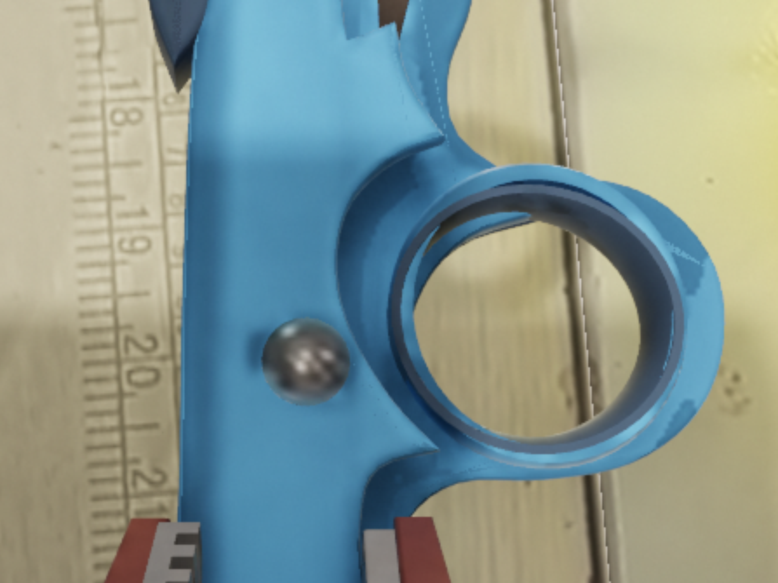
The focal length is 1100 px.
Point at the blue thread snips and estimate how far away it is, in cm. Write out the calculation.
Location: (333, 225)
Edges: (181, 298), (715, 265)
Span in the image = √((715 - 181)² + (298 - 265)²) = 535 px
Physical span ≈ 5.8 cm
Depth = focal length · physical span / span in the image = 1100 · 5.8 / 535 = 11.9 cm
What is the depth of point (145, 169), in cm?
20.7
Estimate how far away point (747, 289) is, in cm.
20.6
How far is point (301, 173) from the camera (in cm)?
10.9
